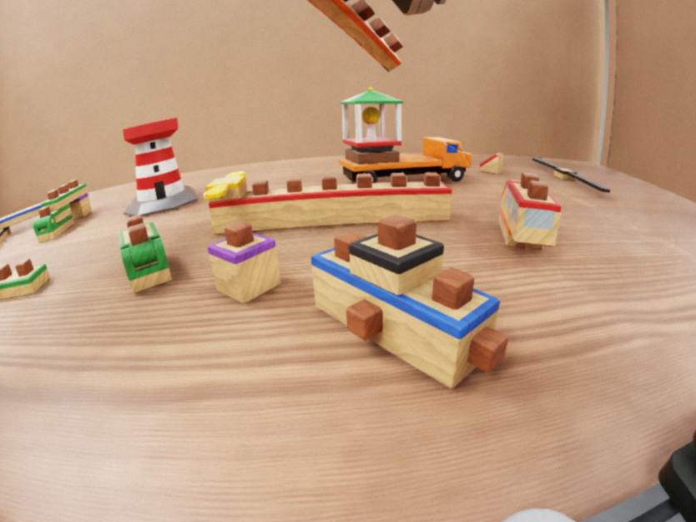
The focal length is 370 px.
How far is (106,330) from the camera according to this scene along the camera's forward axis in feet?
0.64

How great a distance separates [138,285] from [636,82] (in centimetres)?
98.9

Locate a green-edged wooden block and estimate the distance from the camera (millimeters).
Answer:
(37, 275), 253 millimeters

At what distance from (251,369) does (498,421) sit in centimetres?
11.1

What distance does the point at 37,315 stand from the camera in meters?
0.21

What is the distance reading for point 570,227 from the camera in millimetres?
330

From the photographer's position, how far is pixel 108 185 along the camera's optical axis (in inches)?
27.59

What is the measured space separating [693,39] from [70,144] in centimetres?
132.3

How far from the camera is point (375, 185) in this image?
34.1 centimetres

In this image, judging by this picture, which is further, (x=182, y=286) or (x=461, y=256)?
(x=461, y=256)

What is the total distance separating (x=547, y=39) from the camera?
677 mm

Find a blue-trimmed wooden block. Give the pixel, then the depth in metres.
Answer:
(466, 340), 0.136 metres

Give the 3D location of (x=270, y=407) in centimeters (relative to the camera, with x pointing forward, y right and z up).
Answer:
(14.0, -3.2, -5.9)

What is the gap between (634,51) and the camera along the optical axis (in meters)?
0.58

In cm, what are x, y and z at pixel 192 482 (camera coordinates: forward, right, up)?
(10.6, -5.6, -7.6)

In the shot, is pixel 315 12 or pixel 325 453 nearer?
pixel 325 453

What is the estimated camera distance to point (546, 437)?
0.378 feet

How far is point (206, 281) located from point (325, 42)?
0.60 metres

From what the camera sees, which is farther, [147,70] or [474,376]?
[147,70]
